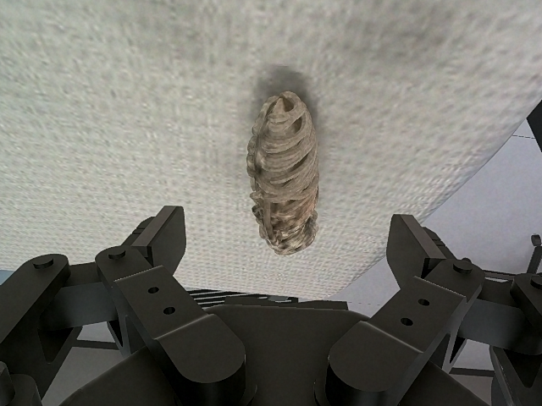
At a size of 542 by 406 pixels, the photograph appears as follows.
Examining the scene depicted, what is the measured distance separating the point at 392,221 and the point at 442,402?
0.288 ft

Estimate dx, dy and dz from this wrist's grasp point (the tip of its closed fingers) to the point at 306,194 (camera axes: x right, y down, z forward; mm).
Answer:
(13, -14, 40)

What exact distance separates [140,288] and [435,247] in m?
0.09

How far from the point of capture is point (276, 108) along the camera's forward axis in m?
0.17

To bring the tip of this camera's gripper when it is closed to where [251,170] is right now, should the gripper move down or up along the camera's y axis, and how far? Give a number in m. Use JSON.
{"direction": "up", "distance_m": 0.027}

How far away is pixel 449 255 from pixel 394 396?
75 millimetres

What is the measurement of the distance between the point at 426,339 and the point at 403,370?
1.3cm

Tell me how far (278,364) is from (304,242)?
18.3 cm

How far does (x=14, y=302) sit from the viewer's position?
86 mm

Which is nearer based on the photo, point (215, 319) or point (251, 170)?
point (215, 319)

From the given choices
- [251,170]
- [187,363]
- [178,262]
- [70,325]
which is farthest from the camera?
[251,170]

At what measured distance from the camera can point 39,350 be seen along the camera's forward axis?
88mm

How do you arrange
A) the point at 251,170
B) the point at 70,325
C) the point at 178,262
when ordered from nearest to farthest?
the point at 70,325 < the point at 178,262 < the point at 251,170

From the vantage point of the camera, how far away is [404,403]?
64 mm

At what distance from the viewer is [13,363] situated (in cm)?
7.8

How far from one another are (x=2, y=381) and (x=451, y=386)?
3.32 inches

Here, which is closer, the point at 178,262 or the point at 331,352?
the point at 331,352

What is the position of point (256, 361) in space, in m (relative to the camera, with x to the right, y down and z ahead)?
(-0.003, 0.032, 0.072)

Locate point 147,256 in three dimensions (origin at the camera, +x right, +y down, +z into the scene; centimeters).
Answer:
(-4.0, 1.7, 11.6)

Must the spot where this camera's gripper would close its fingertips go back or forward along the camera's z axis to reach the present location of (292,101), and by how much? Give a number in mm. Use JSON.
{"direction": "forward", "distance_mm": 20}

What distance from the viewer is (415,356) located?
0.06 m

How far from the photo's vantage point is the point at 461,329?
0.10 metres

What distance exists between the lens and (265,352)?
74mm

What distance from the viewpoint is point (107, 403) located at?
0.06 meters

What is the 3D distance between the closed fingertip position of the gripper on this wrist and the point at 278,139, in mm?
43

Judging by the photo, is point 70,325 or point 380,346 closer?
point 380,346

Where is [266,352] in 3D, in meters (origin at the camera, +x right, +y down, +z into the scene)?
(-0.001, 0.031, 0.074)
